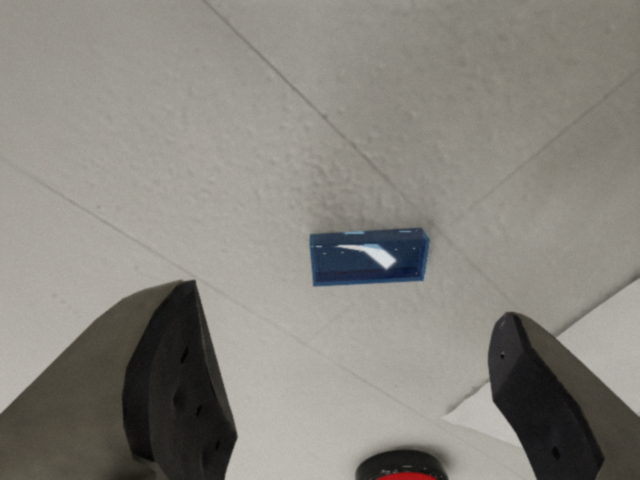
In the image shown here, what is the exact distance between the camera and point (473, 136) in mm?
102

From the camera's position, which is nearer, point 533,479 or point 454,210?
point 454,210

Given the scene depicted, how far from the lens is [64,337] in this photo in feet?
0.490

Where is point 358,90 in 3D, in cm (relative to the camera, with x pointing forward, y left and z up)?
(9.5, -1.3, 5.1)

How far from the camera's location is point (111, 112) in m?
0.098

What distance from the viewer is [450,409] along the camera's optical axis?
18.1 cm

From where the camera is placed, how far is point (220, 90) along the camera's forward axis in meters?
0.095

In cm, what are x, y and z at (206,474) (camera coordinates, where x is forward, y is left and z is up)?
(6.4, 2.6, -5.4)

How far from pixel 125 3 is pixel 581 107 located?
0.153 m

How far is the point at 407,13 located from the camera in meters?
0.085

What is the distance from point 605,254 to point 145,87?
7.86 inches

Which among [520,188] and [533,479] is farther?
[533,479]

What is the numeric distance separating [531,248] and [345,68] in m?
0.110

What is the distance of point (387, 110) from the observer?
0.098 meters

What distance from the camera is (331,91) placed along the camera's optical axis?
9.5 centimetres

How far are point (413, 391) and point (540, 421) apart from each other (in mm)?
125

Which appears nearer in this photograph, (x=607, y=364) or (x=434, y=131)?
(x=434, y=131)
